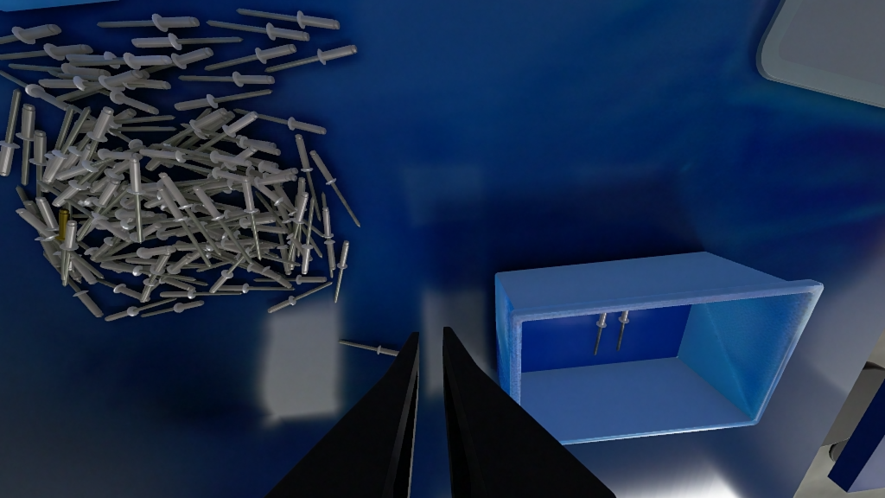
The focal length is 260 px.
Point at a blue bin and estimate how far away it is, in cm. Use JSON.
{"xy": [726, 348], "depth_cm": 16.2}
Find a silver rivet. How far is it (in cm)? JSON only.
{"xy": [134, 166], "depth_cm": 12.4}
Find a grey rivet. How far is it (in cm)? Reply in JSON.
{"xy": [138, 77], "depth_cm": 11.6}
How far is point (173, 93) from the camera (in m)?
0.128
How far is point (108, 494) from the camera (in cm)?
23.2
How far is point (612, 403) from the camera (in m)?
0.169
